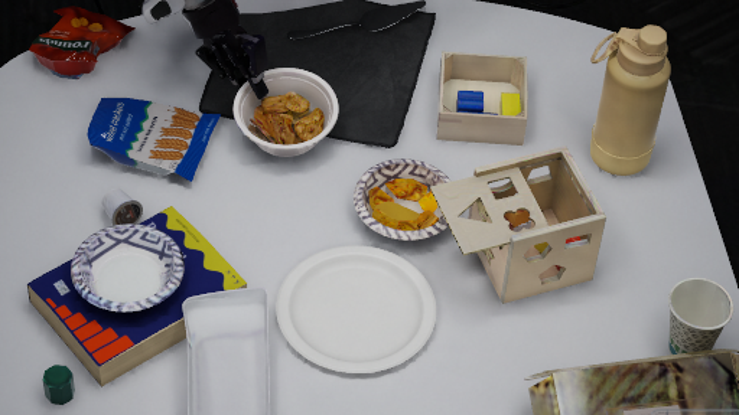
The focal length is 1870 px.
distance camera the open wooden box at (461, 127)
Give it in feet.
9.2 ft.
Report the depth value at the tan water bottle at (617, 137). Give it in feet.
9.0 ft.
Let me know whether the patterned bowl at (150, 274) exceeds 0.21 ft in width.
Yes.
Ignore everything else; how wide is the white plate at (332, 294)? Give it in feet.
0.7 ft.
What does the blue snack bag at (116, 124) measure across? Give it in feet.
0.6 ft.
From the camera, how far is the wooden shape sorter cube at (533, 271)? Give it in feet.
8.5 ft.
